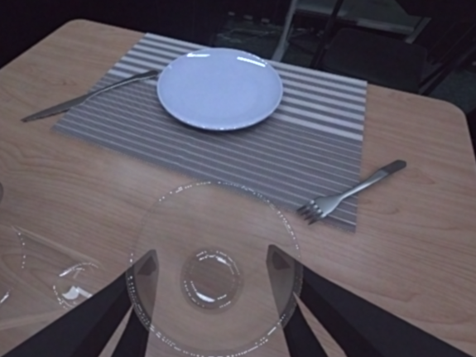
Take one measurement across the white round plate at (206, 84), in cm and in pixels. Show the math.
Actual size ≈ 20.3 cm
Edges: (157, 89), (283, 89)
Apparent size = 283 − 157 = 126 px
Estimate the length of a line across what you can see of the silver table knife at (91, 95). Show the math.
Actual size ≈ 22.4 cm
Edges: (27, 120), (157, 71)
Apparent size = √((157 − 27)² + (120 − 71)²) = 139 px
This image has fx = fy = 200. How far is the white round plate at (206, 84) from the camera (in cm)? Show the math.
Distance = focal length × actual size / apparent size = 200 × 20.3 / 126 = 32.2 cm
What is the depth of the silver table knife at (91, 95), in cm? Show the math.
Distance = focal length × actual size / apparent size = 200 × 22.4 / 139 = 32.2 cm
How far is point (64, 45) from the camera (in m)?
0.405
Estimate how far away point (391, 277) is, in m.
0.211
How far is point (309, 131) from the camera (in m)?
0.299
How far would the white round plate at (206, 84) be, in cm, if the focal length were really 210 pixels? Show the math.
Distance = focal length × actual size / apparent size = 210 × 20.3 / 126 = 33.8 cm
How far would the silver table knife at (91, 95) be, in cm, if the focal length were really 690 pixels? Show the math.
Distance = focal length × actual size / apparent size = 690 × 22.4 / 139 = 111.2 cm
